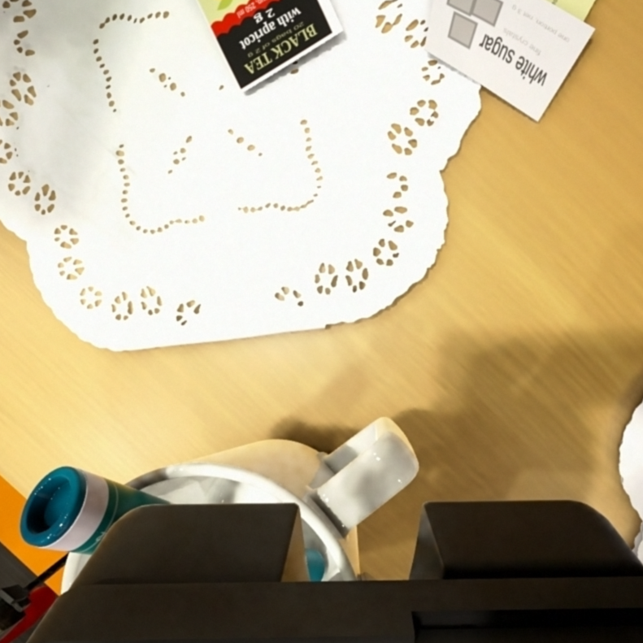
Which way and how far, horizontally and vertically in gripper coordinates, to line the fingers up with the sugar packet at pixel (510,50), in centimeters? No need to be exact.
You'd move 7 centimeters right and 18 centimeters up.
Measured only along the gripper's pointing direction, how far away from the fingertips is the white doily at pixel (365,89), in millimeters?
Close to 127 millimeters.
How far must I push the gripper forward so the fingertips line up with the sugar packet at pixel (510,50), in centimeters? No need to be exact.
About 12 centimeters, forward only.
